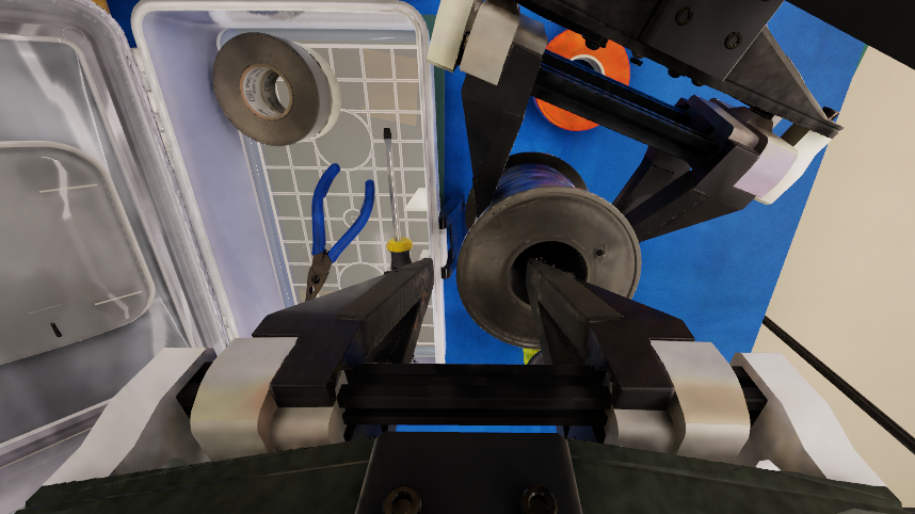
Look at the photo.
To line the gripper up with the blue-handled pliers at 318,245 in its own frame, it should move 0.15 meters left and 0.08 meters down.
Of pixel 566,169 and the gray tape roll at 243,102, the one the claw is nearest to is pixel 566,169.
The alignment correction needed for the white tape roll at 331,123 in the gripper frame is 0.12 meters left and 0.03 meters up.
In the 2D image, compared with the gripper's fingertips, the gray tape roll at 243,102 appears higher.
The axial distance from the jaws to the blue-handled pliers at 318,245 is 0.15 meters.
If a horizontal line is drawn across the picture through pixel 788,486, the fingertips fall above it.
